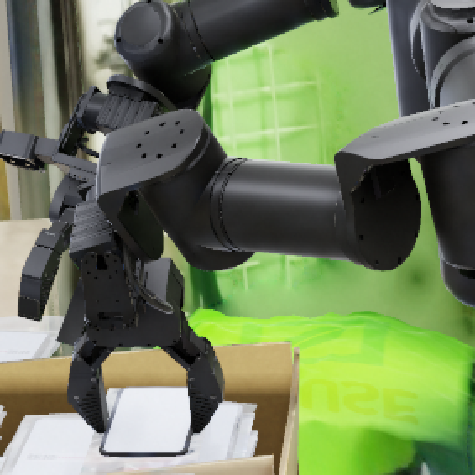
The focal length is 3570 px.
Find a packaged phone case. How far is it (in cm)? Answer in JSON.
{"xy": [160, 417], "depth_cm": 317.1}
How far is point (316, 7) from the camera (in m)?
3.811
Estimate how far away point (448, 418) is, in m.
4.258
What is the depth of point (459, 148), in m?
2.733
